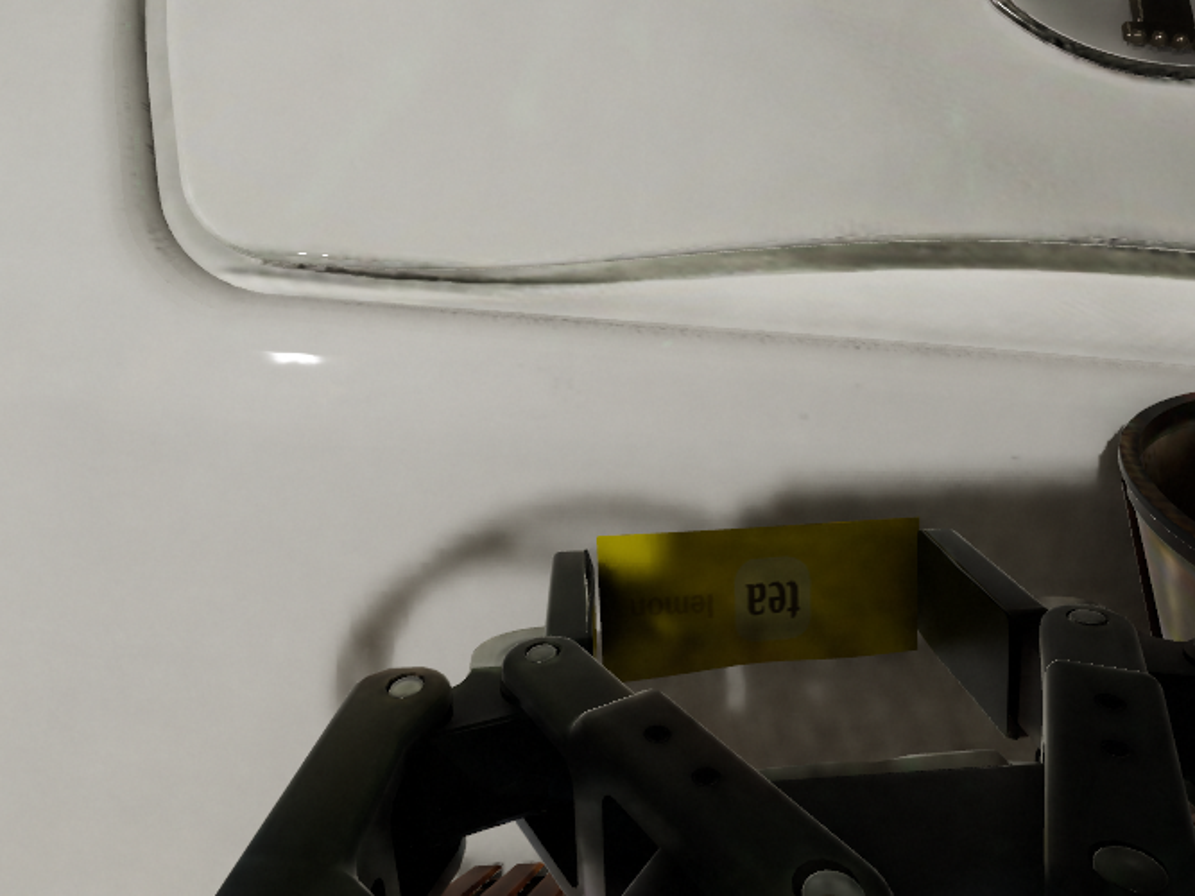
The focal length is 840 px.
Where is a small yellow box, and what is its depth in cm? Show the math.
Location: (713, 619)
Opposite edges: (600, 609), (917, 590)
Size in pixels = sqrt((917 - 600)^2 + (609 - 590)^2) = 318 px
True size: about 6.2 cm
Depth = focal length * true size / size in pixels = 840 * 6.2 / 318 = 16.4 cm
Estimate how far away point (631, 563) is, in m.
0.160
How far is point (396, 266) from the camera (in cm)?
20.4
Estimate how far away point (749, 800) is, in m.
0.082
